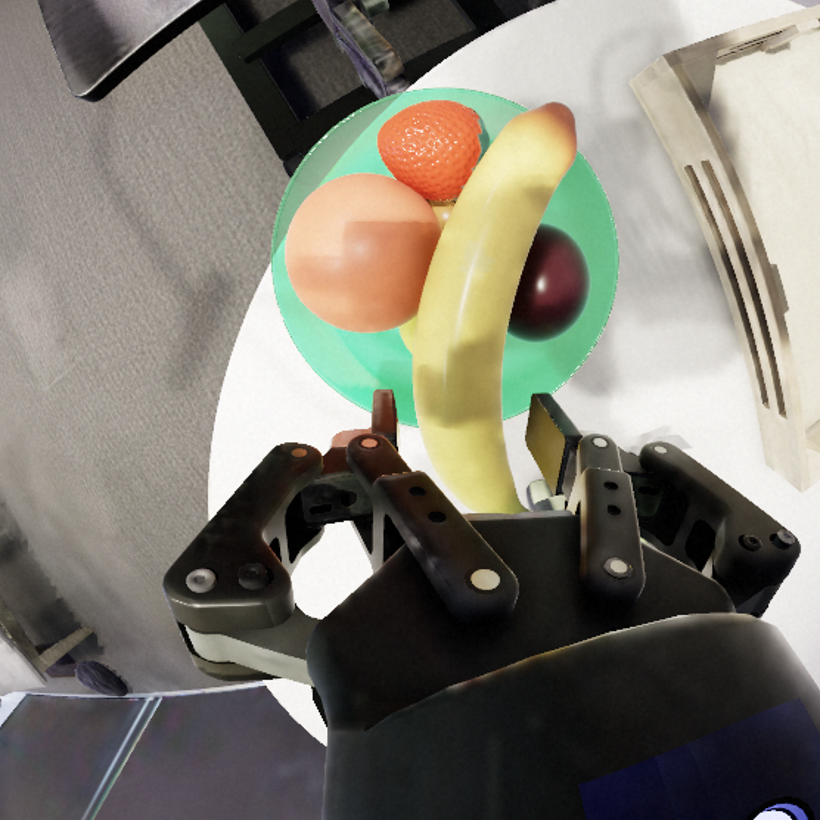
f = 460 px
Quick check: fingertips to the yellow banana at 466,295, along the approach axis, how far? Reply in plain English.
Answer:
Roughly 0.2 inches.
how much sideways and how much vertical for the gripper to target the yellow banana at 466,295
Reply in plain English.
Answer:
0.0 inches to the right and 1.7 inches up in the end effector's frame.
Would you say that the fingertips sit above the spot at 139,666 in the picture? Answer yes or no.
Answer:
Yes.
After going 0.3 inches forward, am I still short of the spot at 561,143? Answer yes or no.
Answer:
Yes
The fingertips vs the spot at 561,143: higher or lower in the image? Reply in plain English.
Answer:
In the image, the fingertips appear lower than the spot at 561,143.
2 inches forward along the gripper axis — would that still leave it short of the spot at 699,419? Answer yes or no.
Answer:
Yes
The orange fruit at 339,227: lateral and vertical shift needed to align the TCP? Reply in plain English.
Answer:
I'd say 1.8 inches to the left and 2.6 inches up.
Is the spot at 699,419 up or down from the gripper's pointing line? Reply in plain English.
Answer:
In the end effector's frame, the vertical direction toward the spot at 699,419 is down.
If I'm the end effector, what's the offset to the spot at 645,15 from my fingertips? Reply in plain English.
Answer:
Shift 5.7 inches to the right, 8.7 inches up and 4.9 inches forward.
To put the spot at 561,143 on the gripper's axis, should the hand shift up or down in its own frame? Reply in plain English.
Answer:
For pointing at the spot at 561,143, the required vertical shift in the gripper frame is up.
